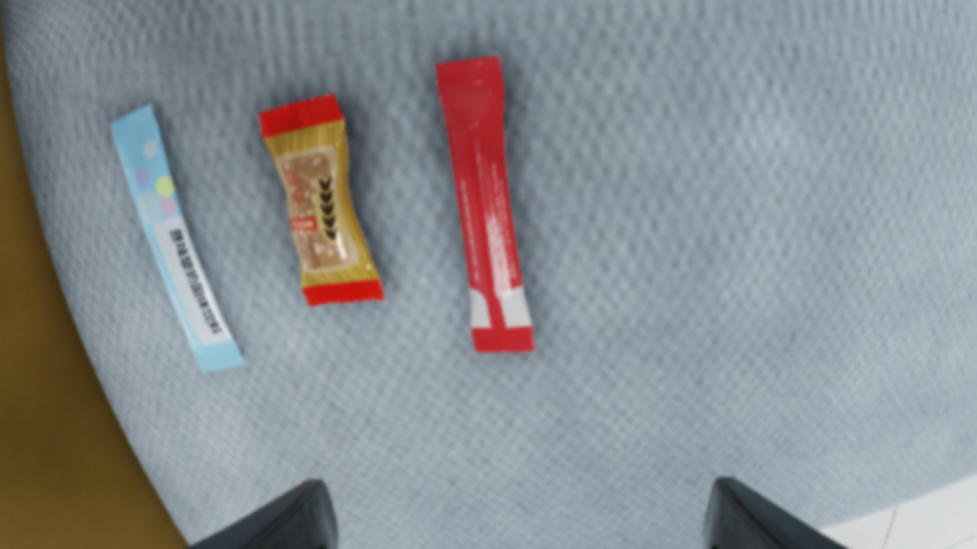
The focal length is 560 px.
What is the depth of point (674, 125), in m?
0.178
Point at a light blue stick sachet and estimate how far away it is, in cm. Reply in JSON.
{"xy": [191, 302], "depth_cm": 18.2}
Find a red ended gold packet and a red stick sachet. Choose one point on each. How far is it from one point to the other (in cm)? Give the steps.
Red ended gold packet: pixel (314, 174), depth ≈ 16.4 cm
Red stick sachet: pixel (508, 310), depth ≈ 18.5 cm
Difference in the image plane ≈ 7.4 cm
Depth difference = 18.5 - 16.4 = 2.1 cm
Straight-line distance = sqrt(difference in the image plane^2 + depth difference^2) = sqrt(7.4^2 + 2.1^2) = 7.7 cm
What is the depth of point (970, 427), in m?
0.228
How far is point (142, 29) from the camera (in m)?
0.156
